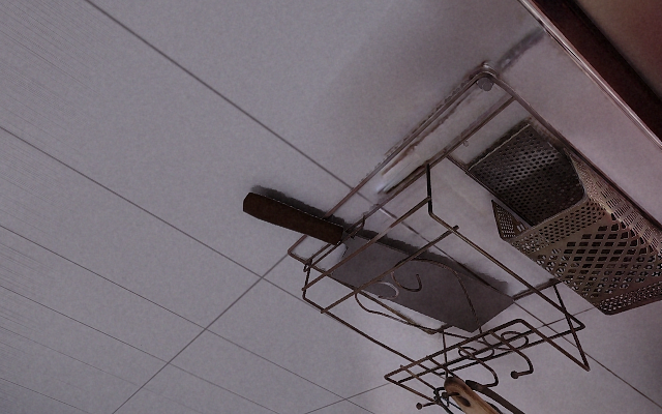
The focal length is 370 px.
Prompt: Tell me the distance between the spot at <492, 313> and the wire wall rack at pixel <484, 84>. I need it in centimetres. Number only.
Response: 27.5

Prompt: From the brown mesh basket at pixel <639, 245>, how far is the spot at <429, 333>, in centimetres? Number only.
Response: 28.7

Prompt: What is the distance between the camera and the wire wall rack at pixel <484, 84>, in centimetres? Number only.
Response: 26.6

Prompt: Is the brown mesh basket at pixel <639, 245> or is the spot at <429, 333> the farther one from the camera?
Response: spot at <429, 333>

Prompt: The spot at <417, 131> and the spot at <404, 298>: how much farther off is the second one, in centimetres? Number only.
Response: 13.3

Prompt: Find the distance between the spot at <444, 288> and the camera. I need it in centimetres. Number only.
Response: 41.4

